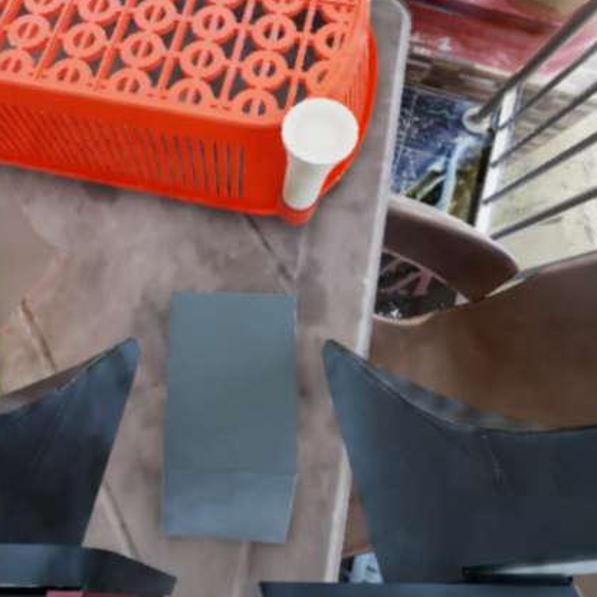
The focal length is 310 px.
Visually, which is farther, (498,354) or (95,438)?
(498,354)

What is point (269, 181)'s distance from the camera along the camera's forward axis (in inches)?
7.07

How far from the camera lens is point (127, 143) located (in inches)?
6.14

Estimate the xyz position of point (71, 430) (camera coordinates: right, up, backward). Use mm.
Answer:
(-69, -38, -85)

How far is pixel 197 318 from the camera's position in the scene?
15.0 centimetres

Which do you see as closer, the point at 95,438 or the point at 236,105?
the point at 95,438

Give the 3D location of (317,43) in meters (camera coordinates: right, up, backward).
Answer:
(0.007, 0.135, -0.154)

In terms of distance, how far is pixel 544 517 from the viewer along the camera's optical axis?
5.8 cm

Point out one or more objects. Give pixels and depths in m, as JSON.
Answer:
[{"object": "red basket", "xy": [312, 158], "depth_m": 0.127}, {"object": "dark gray box", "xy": [246, 383], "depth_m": 0.149}]

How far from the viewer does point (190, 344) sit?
0.147 metres

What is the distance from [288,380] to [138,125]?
153 mm

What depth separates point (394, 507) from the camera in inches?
3.95

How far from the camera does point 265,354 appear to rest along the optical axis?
15.3 centimetres

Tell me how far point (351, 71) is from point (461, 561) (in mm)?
194

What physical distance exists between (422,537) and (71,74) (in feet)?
0.758

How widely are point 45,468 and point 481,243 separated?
1.219 feet

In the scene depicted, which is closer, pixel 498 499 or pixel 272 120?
pixel 498 499

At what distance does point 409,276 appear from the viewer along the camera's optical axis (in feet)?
2.971
